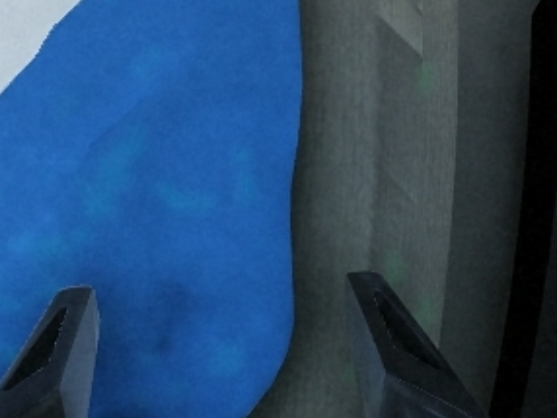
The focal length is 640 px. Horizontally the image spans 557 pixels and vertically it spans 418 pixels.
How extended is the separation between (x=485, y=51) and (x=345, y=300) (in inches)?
14.16

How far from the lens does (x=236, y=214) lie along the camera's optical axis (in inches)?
4.21

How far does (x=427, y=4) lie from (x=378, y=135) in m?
0.03

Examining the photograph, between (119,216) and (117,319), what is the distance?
0.062 ft

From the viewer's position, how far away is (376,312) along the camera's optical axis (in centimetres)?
8.9

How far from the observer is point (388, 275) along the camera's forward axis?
125 millimetres

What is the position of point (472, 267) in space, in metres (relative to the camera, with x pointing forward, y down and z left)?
(0.430, 0.038, -0.135)

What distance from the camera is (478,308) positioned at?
1.417ft

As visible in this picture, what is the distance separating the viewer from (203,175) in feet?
0.35

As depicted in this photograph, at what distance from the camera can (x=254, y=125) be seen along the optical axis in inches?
4.13

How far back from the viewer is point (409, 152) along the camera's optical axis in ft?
0.41

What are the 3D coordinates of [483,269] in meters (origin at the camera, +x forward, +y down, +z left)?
(0.428, 0.039, -0.143)

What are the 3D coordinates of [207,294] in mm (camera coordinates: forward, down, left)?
(112, 15, 13)

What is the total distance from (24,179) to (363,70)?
65 mm

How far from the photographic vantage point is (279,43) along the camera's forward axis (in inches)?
4.11

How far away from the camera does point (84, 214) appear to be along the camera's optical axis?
0.11 meters
